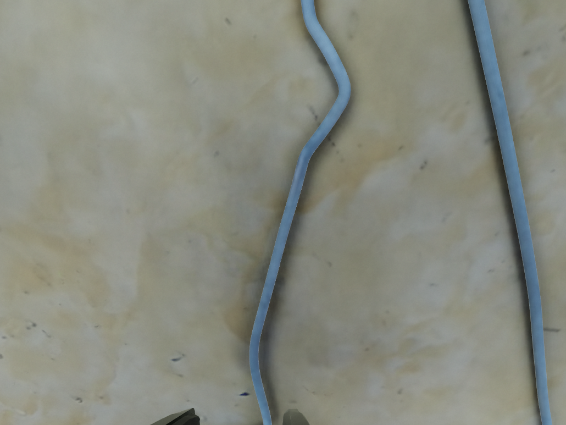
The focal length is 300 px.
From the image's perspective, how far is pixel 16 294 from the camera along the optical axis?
4.84 inches

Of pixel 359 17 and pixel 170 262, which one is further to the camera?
pixel 170 262

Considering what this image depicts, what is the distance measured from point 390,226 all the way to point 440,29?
0.208 ft

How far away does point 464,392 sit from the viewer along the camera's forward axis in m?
0.13

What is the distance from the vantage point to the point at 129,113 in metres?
0.10

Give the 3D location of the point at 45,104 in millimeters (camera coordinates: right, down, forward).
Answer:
(-77, -35, 102)

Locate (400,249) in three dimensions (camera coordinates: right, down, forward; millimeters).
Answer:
(45, 14, 109)

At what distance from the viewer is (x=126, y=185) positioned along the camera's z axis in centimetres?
10.8

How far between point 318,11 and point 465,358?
0.14m

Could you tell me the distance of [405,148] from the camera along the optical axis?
99 mm

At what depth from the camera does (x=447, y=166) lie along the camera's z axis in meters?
0.10

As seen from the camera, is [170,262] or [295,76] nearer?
[295,76]

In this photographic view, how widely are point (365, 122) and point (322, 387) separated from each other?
11.3 centimetres

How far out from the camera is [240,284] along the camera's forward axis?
11.7 cm

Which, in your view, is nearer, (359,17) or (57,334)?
(359,17)

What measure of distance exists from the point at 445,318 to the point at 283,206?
3.18 inches

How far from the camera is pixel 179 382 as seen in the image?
0.433ft

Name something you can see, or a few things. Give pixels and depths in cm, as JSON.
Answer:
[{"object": "blue hanger", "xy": [537, 324], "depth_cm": 11.0}]
